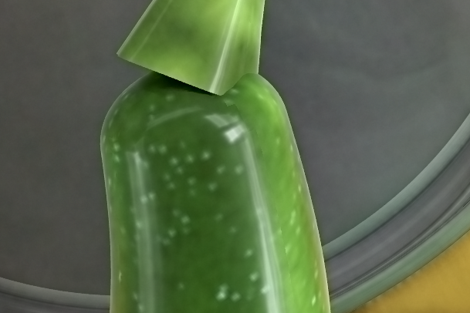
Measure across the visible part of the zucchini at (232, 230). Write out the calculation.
Actual size ≈ 3.7 cm
Opposite edges: (109, 232), (317, 229)
Size in the image = √((317 - 109)² + (232 - 229)²) = 208 px
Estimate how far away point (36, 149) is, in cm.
22.1
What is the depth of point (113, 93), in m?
0.218
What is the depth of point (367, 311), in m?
0.242
